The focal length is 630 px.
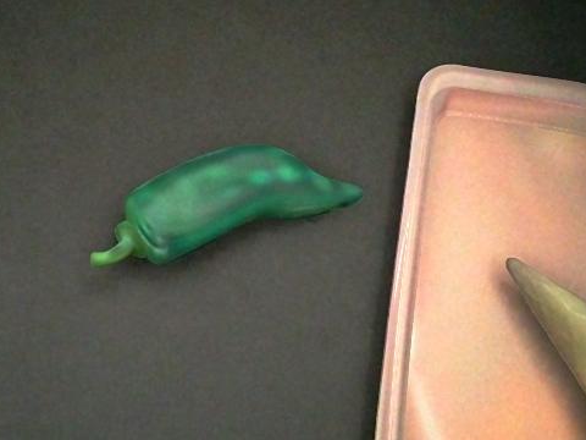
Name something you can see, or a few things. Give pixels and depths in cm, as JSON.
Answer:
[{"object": "green chili", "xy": [219, 185], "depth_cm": 22.5}]

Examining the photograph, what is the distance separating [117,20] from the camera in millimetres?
280

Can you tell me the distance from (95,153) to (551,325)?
184 millimetres

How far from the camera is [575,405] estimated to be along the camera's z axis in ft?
0.758

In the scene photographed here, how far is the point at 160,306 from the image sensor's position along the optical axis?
0.744ft

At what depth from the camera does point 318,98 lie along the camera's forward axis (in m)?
0.276

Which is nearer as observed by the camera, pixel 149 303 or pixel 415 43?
pixel 149 303

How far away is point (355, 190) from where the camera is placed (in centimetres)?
25.4

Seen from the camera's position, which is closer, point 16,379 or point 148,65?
point 16,379

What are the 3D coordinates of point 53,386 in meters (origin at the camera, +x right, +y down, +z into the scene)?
(-0.081, 0.057, 0.210)

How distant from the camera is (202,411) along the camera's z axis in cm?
21.3

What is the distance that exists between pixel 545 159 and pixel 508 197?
27mm

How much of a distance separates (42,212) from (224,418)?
103 millimetres

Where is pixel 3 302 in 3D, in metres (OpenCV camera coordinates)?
(-0.103, 0.029, 0.219)

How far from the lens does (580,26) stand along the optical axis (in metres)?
0.315

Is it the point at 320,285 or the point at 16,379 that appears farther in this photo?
the point at 320,285

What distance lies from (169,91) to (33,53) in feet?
0.200

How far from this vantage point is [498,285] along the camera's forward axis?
0.810 feet
